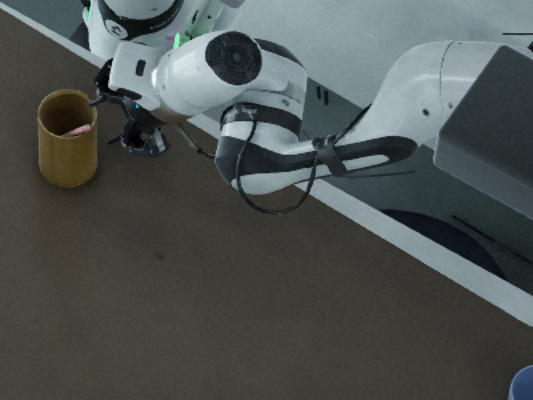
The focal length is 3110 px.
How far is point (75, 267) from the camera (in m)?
4.224
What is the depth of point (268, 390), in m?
4.122
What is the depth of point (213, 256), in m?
4.234
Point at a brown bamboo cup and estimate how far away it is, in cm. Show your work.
Pixel: (53, 118)
Opposite edges: (38, 138), (97, 138)
Span in the image = 97 − 38 = 59 px
Physical span ≈ 7.9 cm
Distance = focal length × physical span / span in the image = 3110 × 7.9 / 59 = 416.4 cm
